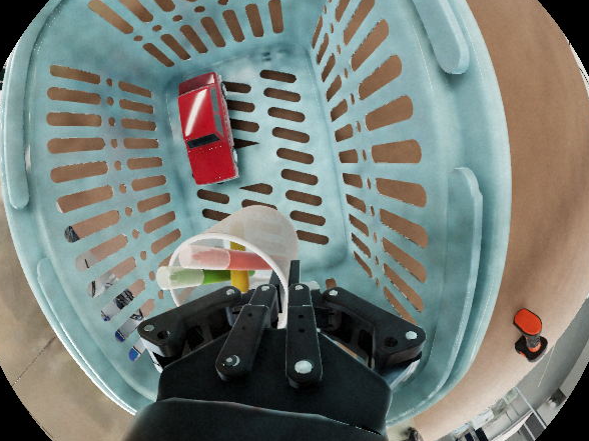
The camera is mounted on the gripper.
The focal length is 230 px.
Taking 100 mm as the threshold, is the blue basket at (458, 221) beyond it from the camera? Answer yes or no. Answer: no
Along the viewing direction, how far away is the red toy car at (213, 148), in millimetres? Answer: roughly 190 mm
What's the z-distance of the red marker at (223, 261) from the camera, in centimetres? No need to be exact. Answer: roughly 14 cm
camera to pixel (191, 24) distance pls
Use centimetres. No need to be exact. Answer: roughly 12 cm
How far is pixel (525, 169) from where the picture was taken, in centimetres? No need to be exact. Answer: roughly 22 cm
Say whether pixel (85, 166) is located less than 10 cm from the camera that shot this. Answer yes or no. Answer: no
